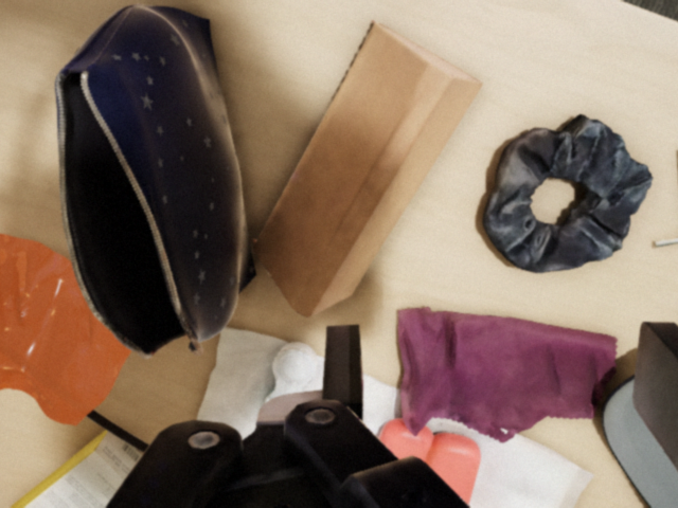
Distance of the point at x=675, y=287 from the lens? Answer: 18 in
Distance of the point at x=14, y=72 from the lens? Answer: 18 in
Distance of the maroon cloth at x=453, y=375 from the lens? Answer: 19 in
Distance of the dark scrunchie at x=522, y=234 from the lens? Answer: 17 in
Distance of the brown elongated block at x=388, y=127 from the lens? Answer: 15 in
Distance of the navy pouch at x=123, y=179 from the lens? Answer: 17 in
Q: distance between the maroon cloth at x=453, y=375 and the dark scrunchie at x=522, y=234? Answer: 4 in
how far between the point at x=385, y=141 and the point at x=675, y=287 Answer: 9 in
